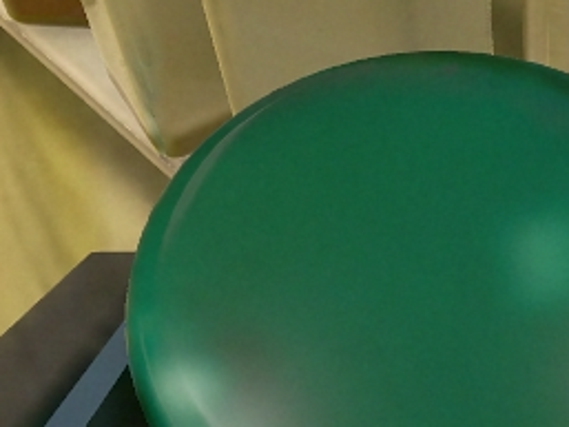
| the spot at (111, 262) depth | 93 mm. |
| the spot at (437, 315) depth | 68 mm. |
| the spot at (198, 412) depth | 67 mm. |
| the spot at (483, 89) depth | 78 mm. |
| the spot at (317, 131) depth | 77 mm. |
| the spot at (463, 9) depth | 246 mm. |
